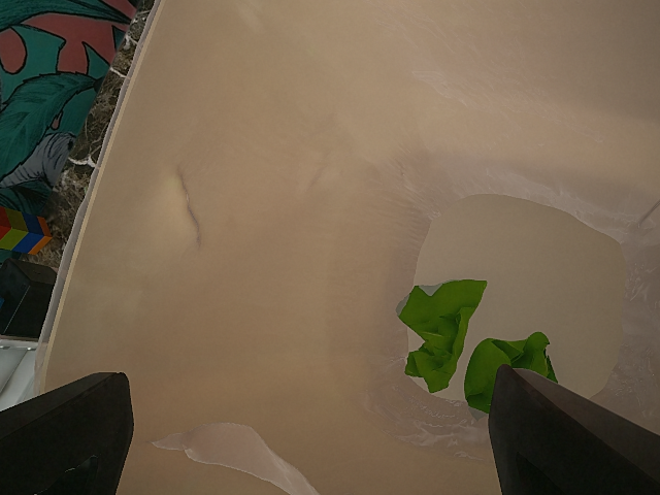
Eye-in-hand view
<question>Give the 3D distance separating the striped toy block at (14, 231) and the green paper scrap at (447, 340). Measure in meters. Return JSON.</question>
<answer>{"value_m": 0.471}</answer>
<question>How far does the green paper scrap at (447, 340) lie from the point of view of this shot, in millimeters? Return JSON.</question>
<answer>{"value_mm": 318}</answer>
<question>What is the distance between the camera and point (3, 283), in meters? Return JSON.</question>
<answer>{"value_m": 0.243}</answer>
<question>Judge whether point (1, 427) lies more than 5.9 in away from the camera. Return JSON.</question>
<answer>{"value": false}</answer>
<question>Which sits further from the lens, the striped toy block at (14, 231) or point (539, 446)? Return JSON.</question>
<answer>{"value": "striped toy block at (14, 231)"}</answer>
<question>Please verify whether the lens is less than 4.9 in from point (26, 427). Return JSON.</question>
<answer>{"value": true}</answer>
